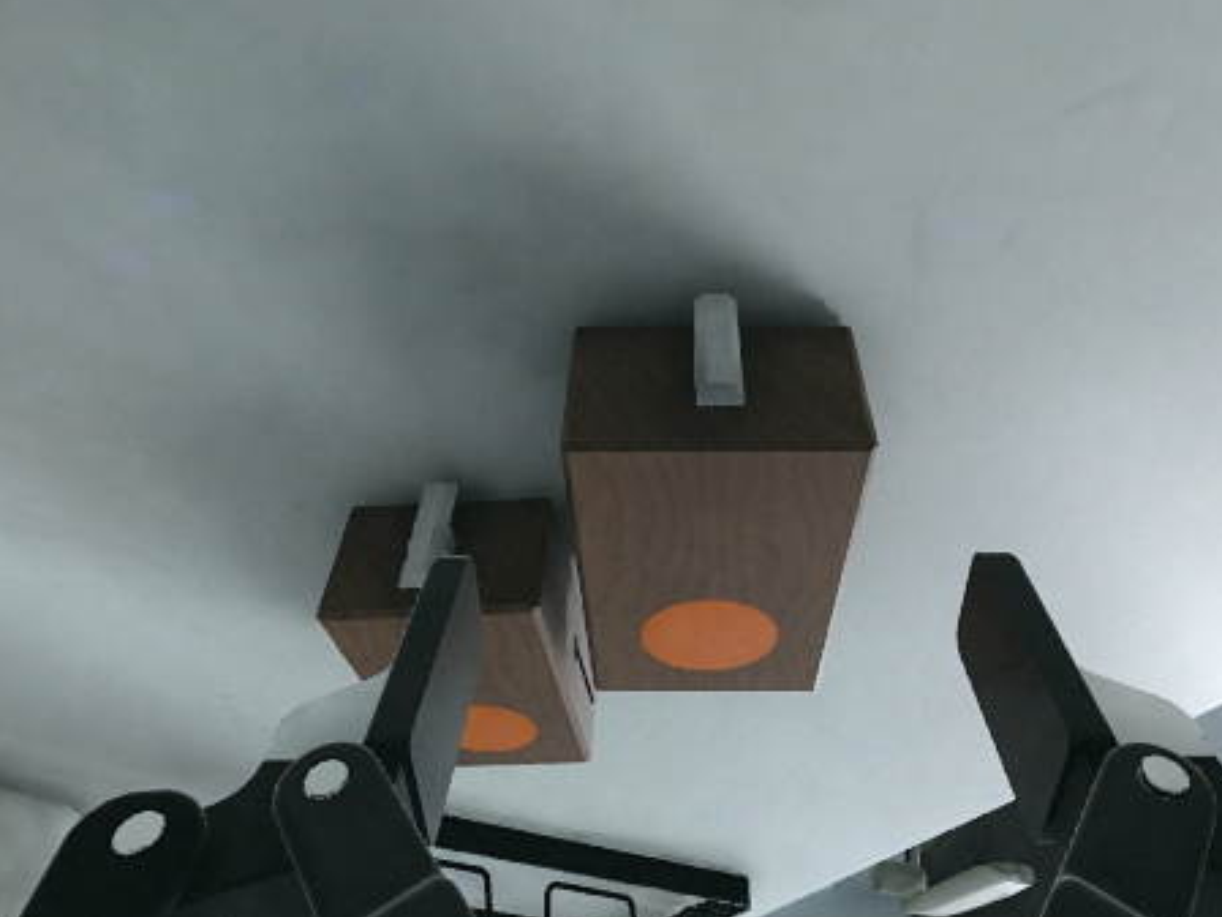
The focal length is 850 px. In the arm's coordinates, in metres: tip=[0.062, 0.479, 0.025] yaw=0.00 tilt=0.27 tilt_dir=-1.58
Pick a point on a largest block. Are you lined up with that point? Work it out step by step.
Largest block: pixel (687, 564)
Where the gripper would land: (716, 512)
Error right in the picture ≈ -0.006 m
Error up in the picture ≈ -0.018 m
Picture right, in the arm's axes = (cos(yaw), sin(yaw)) = (cos(0.00), sin(0.00)) = (1.000, 0.000)
Picture up, in the arm's axes = (-sin(yaw), cos(yaw)) = (0.000, 1.000)
Move = error right * picture right + error up * picture up = -0.006 * (1.000, 0.000) + (-0.018) * (0.000, 1.000) = (-0.006, -0.018) m
Target = tip + move = (0.062, 0.479) + (-0.006, -0.018) = (0.056, 0.461) m
Length of the move = sqrt((-0.006)^2 + (-0.018)^2) = 0.019 m
Lined up (within 0.02 m)? 0.019 < 0.02, so yes
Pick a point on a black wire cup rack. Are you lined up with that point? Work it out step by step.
Black wire cup rack: pixel (510, 844)
Where the gripper would land: (716, 512)
Error right in the picture ≈ -0.079 m
Error up in the picture ≈ -0.265 m
Picture right, in the arm's axes = (cos(yaw), sin(yaw)) = (cos(0.00), sin(0.00)) = (1.000, 0.000)
Picture up, in the arm's axes = (-sin(yaw), cos(yaw)) = (0.000, 1.000)
Move = error right * picture right + error up * picture up = -0.079 * (1.000, 0.000) + (-0.265) * (0.000, 1.000) = (-0.079, -0.265) m
Target = tip + move = (0.062, 0.479) + (-0.079, -0.265) = (-0.017, 0.214) m
Length of the move = sqrt((-0.079)^2 + (-0.265)^2) = 0.277 m
Lined up (within 0.02 m)? 0.277 >= 0.02, so no
